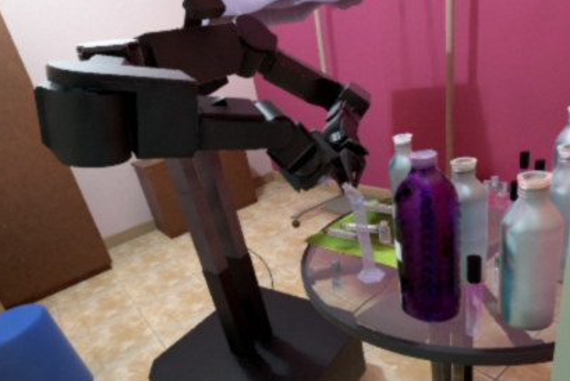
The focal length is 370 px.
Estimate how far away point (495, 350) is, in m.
0.49
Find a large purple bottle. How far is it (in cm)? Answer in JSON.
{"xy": [427, 281], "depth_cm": 53.7}
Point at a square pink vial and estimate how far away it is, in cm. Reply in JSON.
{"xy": [475, 330], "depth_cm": 51.7}
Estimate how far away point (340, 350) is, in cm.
121.2
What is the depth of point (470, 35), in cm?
191.3
